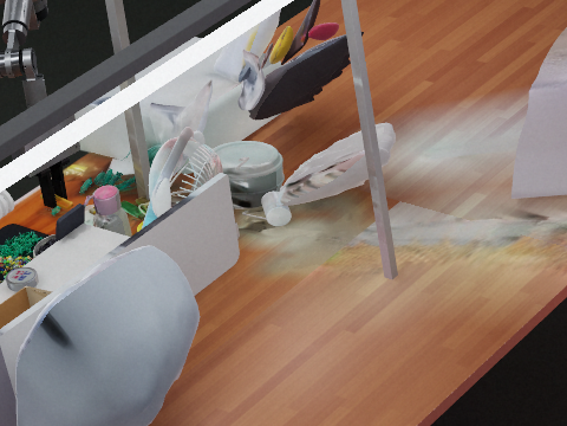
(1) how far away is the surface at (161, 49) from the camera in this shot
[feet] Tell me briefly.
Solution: Roughly 10.4 feet from the viewpoint.
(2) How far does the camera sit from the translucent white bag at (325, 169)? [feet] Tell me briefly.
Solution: It's about 13.5 feet away.
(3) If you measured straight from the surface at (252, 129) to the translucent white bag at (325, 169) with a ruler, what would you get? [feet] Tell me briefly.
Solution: Estimated: 1.5 feet.
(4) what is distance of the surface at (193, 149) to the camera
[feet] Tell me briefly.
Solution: I'd estimate 13.4 feet.
